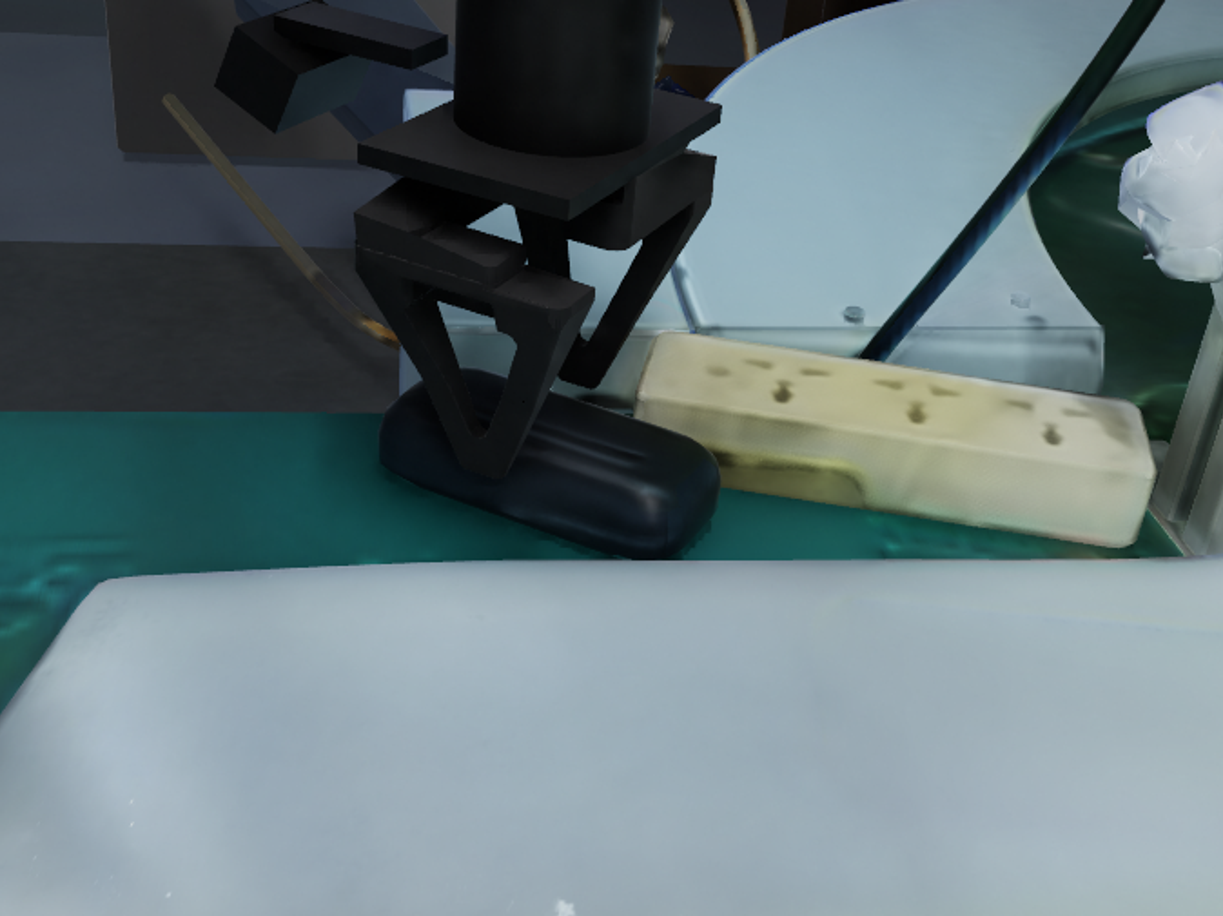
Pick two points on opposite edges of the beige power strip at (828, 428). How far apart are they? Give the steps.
Physical size ≈ 16.9 cm
Edge pixels: (635, 398), (1155, 479)
Apparent size = √((1155 − 635)² + (479 − 398)²) = 526 px
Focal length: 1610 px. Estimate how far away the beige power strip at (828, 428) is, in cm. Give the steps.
Distance = focal length × physical size ÷ apparent size = 1610 × 16.9 ÷ 526 = 51.7 cm
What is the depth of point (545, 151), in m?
0.444
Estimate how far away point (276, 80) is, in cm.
47.6
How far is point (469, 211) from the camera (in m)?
0.465
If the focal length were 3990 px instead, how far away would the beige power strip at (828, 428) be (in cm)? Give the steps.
Distance = focal length × physical size ÷ apparent size = 3990 × 16.9 ÷ 526 = 128.2 cm
